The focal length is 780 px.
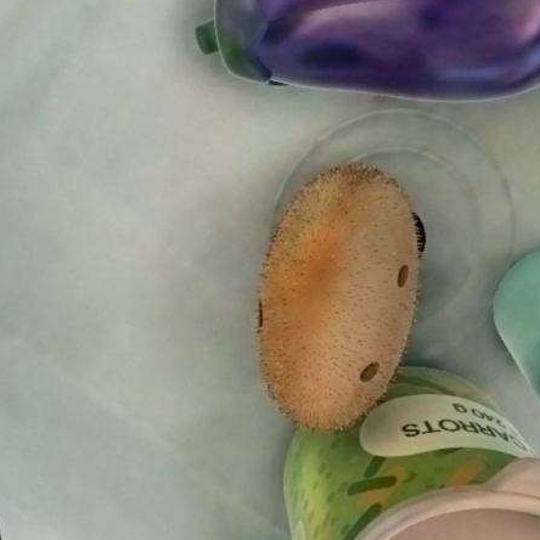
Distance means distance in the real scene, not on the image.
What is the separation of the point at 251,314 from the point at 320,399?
5.0cm

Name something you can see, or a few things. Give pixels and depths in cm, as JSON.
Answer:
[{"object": "purple eggplant", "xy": [360, 5], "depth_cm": 14.1}]

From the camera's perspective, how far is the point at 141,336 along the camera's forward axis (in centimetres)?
19.2

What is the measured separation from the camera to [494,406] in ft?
0.63

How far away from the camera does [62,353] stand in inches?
7.53

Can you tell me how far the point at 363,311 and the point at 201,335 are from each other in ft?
0.20

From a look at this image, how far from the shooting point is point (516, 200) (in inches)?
7.50

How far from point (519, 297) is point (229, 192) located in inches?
2.80

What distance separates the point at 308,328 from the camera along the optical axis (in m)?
0.14

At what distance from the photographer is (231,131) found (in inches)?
7.07

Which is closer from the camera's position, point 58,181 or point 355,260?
point 355,260

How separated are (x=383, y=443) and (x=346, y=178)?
0.06 metres

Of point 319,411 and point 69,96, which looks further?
point 69,96

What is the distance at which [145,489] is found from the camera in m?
0.18

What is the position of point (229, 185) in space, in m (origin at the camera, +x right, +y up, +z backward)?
(-0.009, 0.020, -0.183)

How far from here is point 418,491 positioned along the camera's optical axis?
14.7cm

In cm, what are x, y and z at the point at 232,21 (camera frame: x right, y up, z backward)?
(-0.7, 4.7, -15.1)
